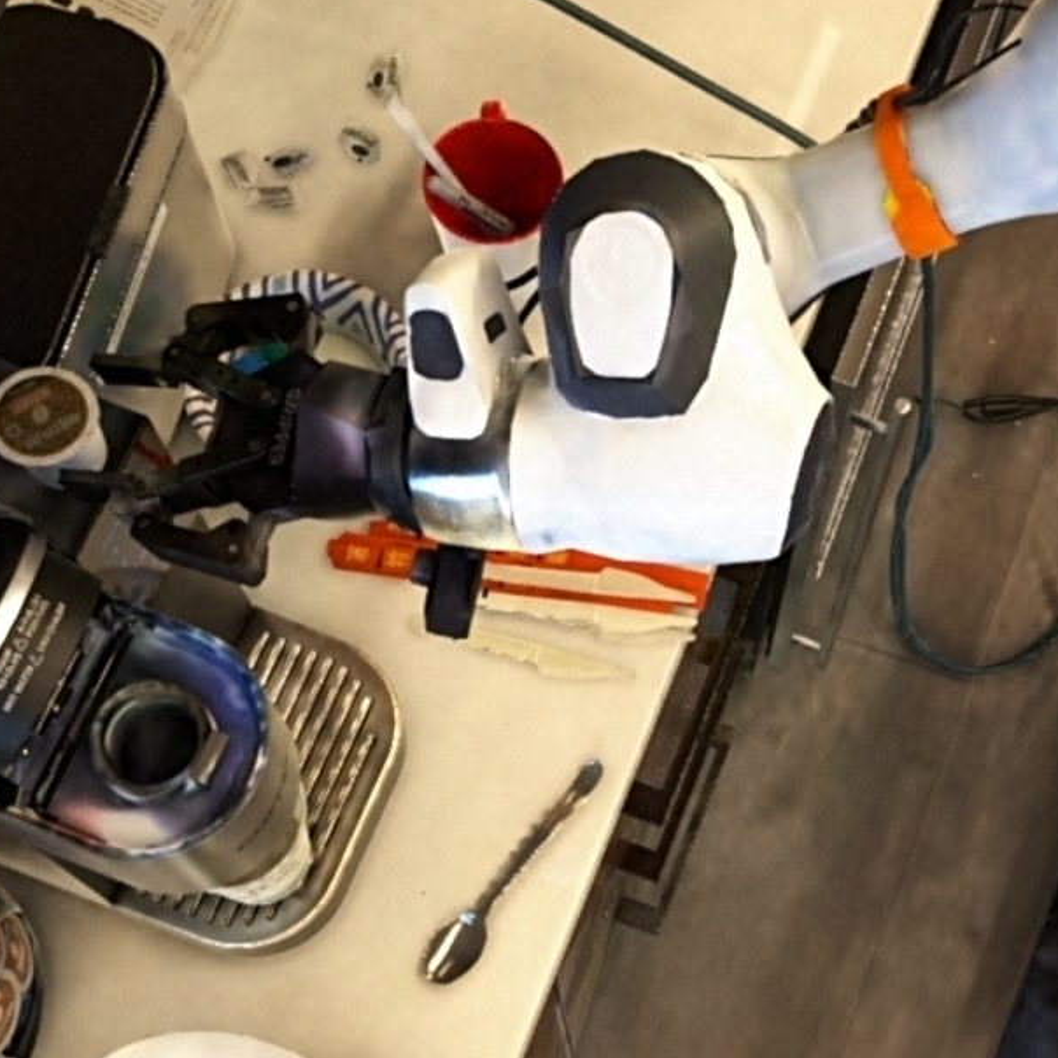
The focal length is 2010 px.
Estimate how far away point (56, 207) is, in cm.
113.3
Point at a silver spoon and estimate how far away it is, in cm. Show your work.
Position in the image: (447, 957)
Edges: (430, 980), (602, 765)
Apparent size = sqrt((602 - 430)^2 + (980 - 765)^2) = 275 px
Physical size ≈ 17.1 cm
Depth = focal length * physical size / apparent size = 2010 * 17.1 / 275 = 125.0 cm
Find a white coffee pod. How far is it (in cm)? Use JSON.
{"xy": [46, 419], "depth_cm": 93.1}
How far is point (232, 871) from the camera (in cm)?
102.9
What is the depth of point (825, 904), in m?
2.15
